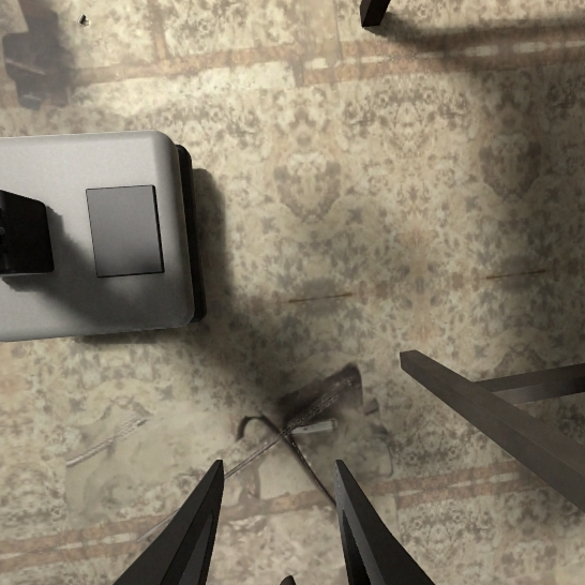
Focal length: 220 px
Farther one, pixel column 303, row 460 or pixel column 575, row 565?
a) pixel column 575, row 565
b) pixel column 303, row 460
a

Is it more than 580mm from the camera to pixel column 246, row 378?
a) Yes
b) No
a

Distance between pixel column 246, row 378 and pixel column 575, row 565 please
a) 933mm
b) 1439mm
b

what is distance of pixel column 260, row 314 to the camera
a) 1412mm
b) 732mm
b

2000mm — is pixel column 498, row 287 closer than that to the camera?
a) Yes
b) No
a

Taking depth into account, what's the distance between pixel column 344, row 237 and pixel column 260, row 314?
a) 784mm
b) 84mm
c) 372mm
d) 176mm
c

Say whether pixel column 14, row 431 is located less than 300mm from the camera that shot this.
a) No
b) Yes
a

Depth to pixel column 344, row 237, please.
a) 726mm
b) 1273mm
a

